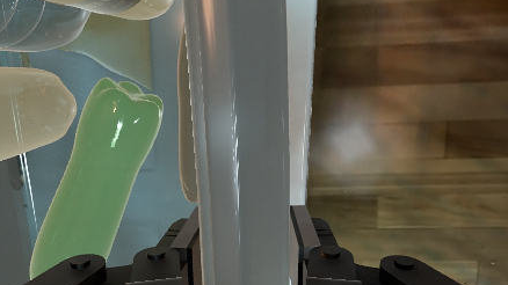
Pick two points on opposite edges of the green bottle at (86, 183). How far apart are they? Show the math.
Actual span ≈ 5.1 cm
Edges: (63, 175), (128, 198)
Apparent span = √((128 − 63)² + (198 − 175)²) = 69 px
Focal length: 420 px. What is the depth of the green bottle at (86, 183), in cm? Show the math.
Depth = focal length × actual span / apparent span = 420 × 5.1 / 69 = 31.0 cm
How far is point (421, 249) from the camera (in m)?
0.47
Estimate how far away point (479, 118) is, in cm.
43.2
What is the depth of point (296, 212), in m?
0.15
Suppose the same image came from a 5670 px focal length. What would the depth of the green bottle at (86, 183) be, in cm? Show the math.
Depth = focal length × actual span / apparent span = 5670 × 5.1 / 69 = 419.1 cm
